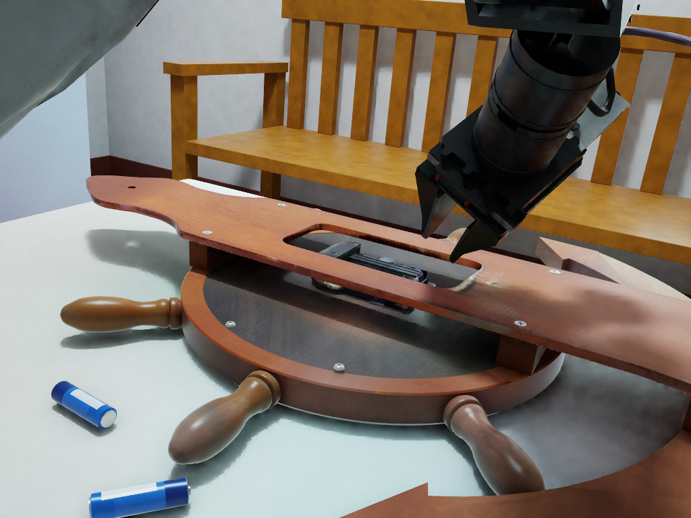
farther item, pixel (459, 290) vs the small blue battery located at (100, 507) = pixel (459, 290)
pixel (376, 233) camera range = 0.594m
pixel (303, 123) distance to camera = 2.349m
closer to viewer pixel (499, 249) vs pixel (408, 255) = pixel (408, 255)
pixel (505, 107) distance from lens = 0.366m
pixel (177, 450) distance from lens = 0.341m
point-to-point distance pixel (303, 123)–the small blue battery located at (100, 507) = 2.139m
